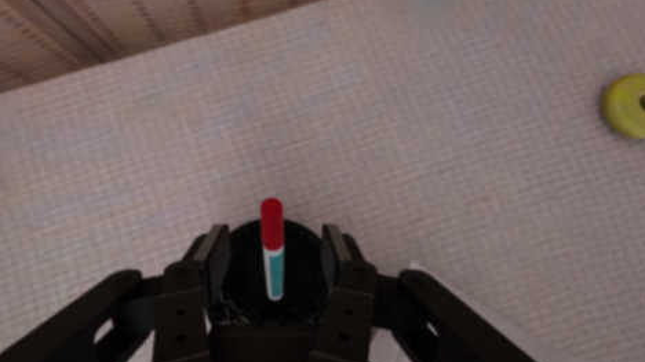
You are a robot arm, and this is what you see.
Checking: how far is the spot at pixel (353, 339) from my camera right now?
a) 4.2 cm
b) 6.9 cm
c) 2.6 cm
b
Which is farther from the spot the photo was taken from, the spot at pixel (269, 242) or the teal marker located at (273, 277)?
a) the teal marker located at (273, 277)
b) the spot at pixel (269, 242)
a
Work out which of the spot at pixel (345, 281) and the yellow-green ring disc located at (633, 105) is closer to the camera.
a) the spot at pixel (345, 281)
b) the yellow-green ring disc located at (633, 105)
a
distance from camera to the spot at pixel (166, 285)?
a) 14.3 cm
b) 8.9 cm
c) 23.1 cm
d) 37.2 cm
b
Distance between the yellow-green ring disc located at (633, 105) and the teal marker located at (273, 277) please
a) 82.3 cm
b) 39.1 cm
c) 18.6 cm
b
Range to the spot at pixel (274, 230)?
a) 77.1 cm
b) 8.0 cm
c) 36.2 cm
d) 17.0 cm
d
